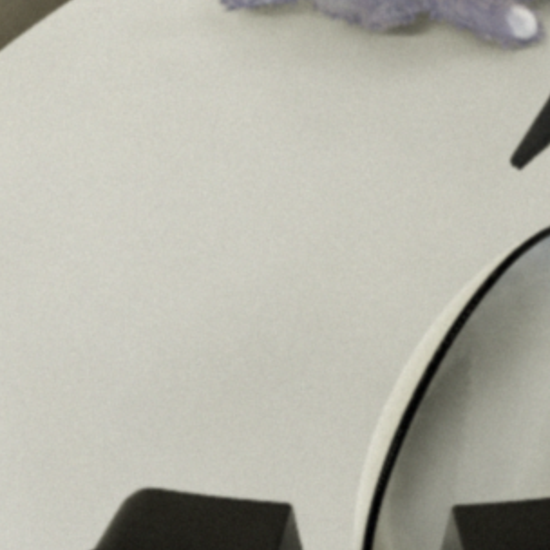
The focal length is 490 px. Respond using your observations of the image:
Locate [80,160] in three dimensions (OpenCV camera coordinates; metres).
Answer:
(-0.181, -0.101, 0.414)

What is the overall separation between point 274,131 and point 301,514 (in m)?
0.258

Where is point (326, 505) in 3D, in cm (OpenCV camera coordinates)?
(2.4, 12.7, 24.6)

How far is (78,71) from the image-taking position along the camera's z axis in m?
0.476

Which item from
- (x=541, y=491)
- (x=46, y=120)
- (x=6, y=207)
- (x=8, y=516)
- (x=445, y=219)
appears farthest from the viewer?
(x=46, y=120)

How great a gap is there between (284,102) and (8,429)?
33.9cm

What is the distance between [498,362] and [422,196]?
15.2cm

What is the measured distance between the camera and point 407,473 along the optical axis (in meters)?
0.145

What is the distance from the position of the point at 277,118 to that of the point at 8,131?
343 mm

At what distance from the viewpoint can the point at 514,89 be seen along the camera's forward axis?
293 millimetres

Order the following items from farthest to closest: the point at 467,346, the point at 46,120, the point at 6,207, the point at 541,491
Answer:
the point at 46,120, the point at 6,207, the point at 541,491, the point at 467,346

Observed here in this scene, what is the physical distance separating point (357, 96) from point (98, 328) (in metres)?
0.252

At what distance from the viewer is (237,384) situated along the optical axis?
0.947 ft

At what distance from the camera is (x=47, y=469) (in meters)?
0.317

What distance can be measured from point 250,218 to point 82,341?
0.155 meters

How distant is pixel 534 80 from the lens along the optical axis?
0.953 ft

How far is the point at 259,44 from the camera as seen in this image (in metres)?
0.390

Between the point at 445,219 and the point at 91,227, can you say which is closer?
the point at 445,219

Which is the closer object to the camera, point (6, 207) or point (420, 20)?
point (420, 20)

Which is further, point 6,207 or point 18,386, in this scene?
point 6,207

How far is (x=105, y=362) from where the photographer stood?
1.076 feet

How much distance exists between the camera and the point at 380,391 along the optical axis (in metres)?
0.258

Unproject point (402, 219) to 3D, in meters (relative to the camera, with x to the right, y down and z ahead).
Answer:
(0.078, -0.034, 0.288)
